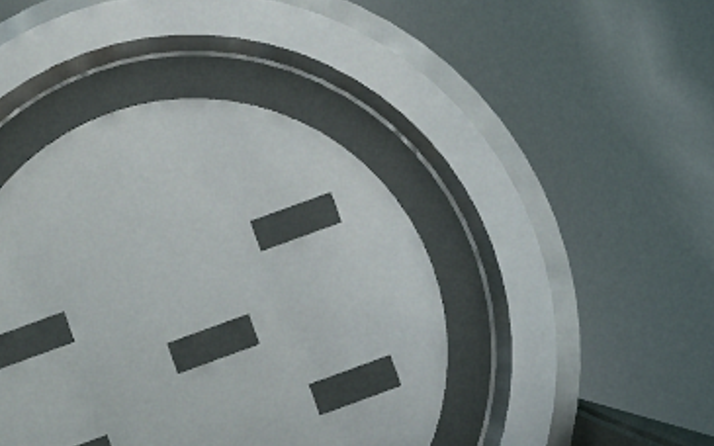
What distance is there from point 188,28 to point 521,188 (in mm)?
34

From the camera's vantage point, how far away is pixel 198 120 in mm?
119

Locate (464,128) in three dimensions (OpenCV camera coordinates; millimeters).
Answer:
(10, -9, 117)

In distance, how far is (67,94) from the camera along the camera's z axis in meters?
0.118

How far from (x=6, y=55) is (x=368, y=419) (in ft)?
0.154

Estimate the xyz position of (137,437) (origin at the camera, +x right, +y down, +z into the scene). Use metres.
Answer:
(-0.020, 0.020, 0.117)

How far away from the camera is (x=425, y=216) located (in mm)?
119

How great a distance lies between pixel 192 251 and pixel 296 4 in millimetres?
25

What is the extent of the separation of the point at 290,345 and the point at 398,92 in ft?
0.083

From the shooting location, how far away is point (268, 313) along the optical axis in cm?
11.8

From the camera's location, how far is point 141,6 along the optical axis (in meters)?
0.116

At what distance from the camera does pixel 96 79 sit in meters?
0.118

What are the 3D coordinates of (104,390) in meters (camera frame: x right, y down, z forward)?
(-0.023, 0.015, 0.117)

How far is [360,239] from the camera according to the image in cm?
11.9

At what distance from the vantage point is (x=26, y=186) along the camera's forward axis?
0.118 meters

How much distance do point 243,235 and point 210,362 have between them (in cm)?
1.2

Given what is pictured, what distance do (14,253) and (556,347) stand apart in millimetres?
50

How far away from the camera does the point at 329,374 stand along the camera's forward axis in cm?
11.8
